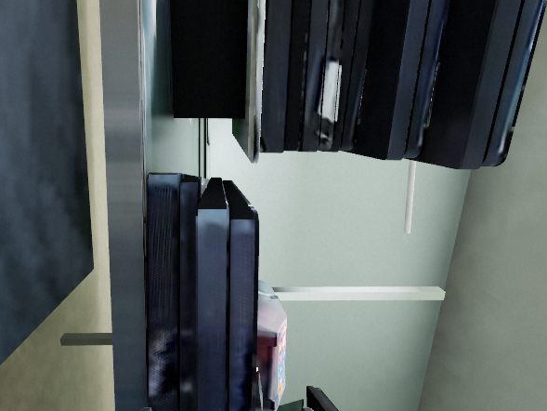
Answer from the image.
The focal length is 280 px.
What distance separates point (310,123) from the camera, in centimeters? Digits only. 23.0
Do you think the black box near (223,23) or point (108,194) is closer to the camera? point (108,194)
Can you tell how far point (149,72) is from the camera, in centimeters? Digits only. 15.1
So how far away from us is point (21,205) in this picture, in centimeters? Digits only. 21.1
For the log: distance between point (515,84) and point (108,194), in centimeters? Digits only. 24.0
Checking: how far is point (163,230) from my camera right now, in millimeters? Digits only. 150
